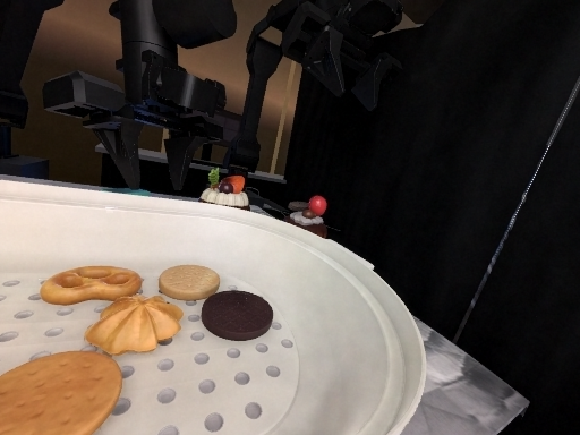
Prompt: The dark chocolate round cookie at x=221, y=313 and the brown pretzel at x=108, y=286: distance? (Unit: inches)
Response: 2.7

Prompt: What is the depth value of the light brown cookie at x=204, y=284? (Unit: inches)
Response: 6.9

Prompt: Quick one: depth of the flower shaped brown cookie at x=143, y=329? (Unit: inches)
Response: 4.8

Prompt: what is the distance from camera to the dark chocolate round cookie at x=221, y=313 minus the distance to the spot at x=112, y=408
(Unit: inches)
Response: 2.4

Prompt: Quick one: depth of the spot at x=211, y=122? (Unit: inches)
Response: 13.6

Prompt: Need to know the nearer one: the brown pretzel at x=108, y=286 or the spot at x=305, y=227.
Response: brown pretzel at x=108, y=286

